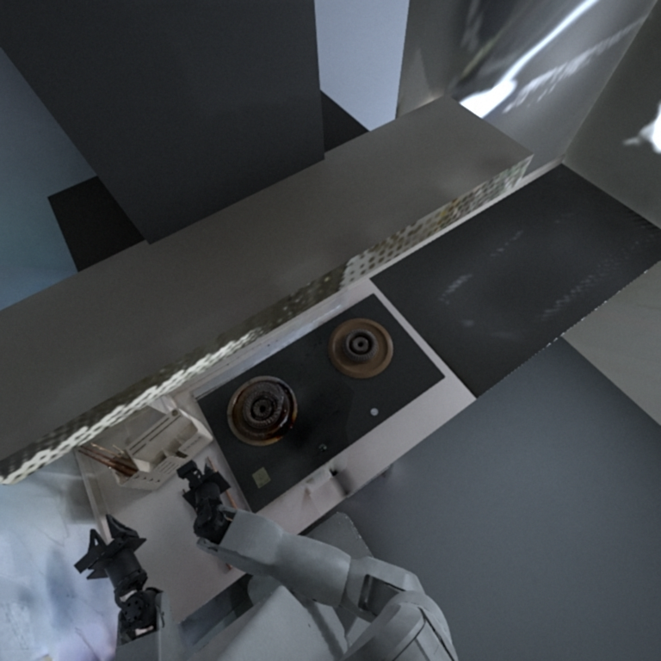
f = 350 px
closer to camera (point (193,160) vs the stained metal disc near (286,399))	point (193,160)
closer to camera (point (237,44) vs the cream utensil holder near (169,446))	point (237,44)
closer to camera (point (98,155) vs point (552,382))	point (98,155)
closer to camera (point (562,588) vs point (322,359))	point (322,359)
camera range to point (465,453)	187.9 cm
spatial distance point (562,588) to the cream utensil holder near (169,446)	183.0 cm
